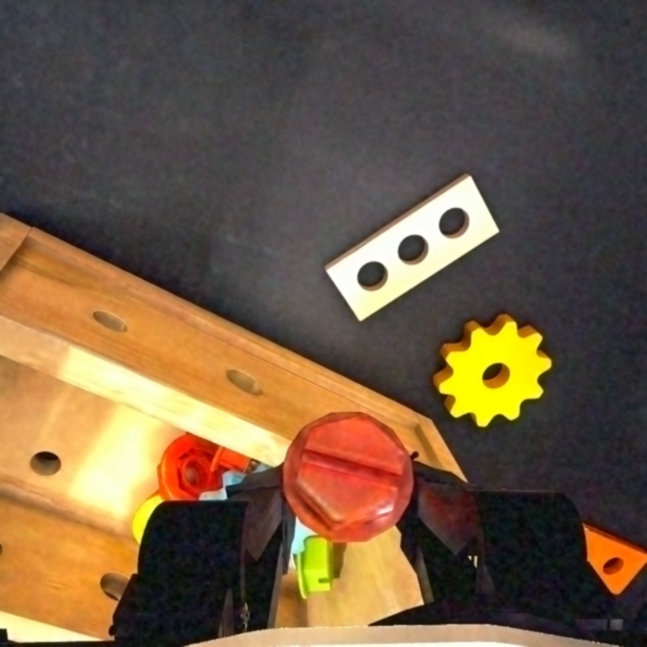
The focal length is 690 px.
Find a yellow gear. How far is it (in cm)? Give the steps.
Position in the image: (476, 357)
Edge pixels: (448, 409), (536, 331)
Apparent size = √((536 - 448)² + (409 - 331)²) = 118 px
True size ≈ 5.4 cm
Distance = focal length · true size / apparent size = 690 · 5.4 / 118 = 31.6 cm
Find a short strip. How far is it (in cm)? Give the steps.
Position in the image: (380, 296)
Edge pixels: (341, 293), (484, 201)
Apparent size = √((484 - 341)² + (293 - 201)²) = 170 px
True size ≈ 7.0 cm
Distance = focal length · true size / apparent size = 690 · 7.0 / 170 = 28.4 cm
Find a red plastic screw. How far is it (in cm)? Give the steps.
Position in the image: (372, 474)
Edge pixels: (315, 420), (380, 533)
Apparent size = √((380 - 315)² + (533 - 420)²) = 130 px
True size ≈ 3.3 cm
Distance = focal length · true size / apparent size = 690 · 3.3 / 130 = 17.5 cm
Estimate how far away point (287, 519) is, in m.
0.18
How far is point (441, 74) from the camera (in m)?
0.27
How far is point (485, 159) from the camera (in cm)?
28.2
